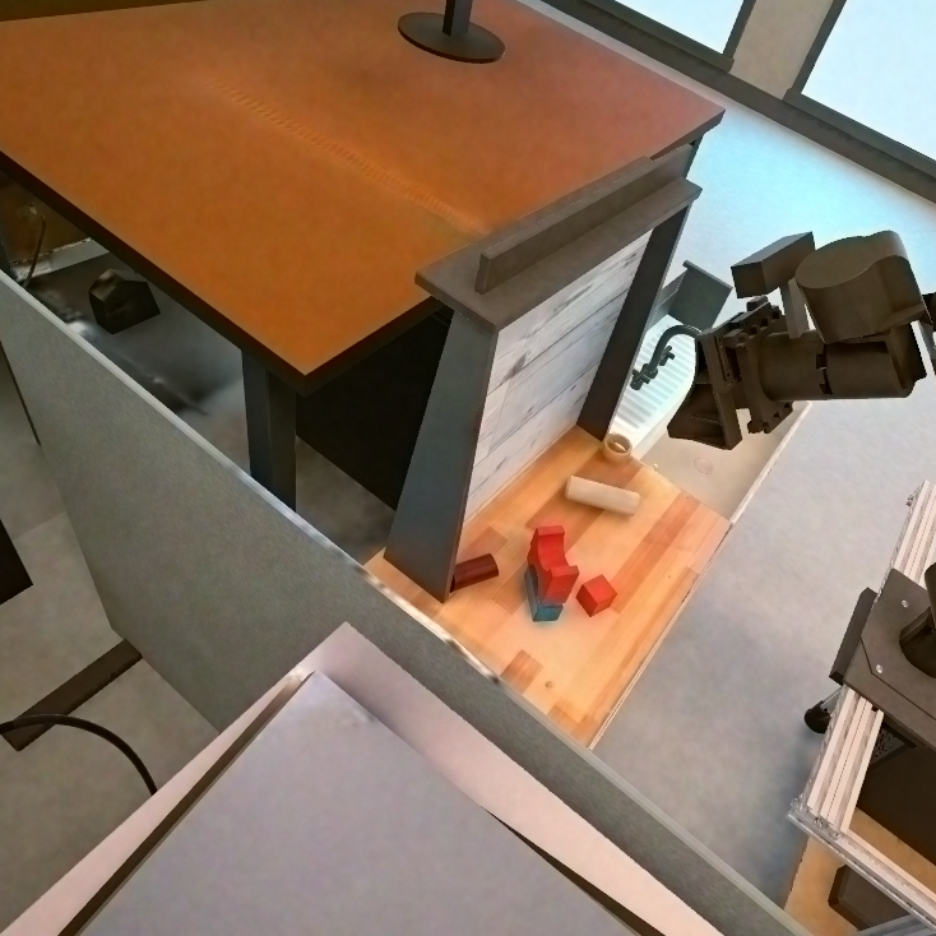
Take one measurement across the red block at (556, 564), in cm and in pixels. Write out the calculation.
True span ≈ 6.8 cm
Opposite edges: (544, 526), (565, 590)
Span in pixels = √((565 - 544)² + (590 - 526)²) = 67 px
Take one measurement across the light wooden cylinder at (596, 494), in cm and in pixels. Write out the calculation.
True span ≈ 9.2 cm
Opposite edges: (566, 486), (638, 505)
Span in pixels = √((638 - 566)² + (505 - 486)²) = 74 px
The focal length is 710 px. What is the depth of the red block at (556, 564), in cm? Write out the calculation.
Distance = focal length × true span / span in pixels = 710 × 6.8 / 67 = 72.1 cm
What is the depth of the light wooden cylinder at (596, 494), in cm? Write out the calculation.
Distance = focal length × true span / span in pixels = 710 × 9.2 / 74 = 88.3 cm
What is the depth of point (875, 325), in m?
0.491
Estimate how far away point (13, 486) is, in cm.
128.8
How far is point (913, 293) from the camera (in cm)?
48.0
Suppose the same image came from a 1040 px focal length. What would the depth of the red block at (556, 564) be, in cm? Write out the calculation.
Distance = focal length × true span / span in pixels = 1040 × 6.8 / 67 = 105.6 cm
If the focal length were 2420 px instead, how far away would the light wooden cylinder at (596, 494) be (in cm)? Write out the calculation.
Distance = focal length × true span / span in pixels = 2420 × 9.2 / 74 = 300.9 cm
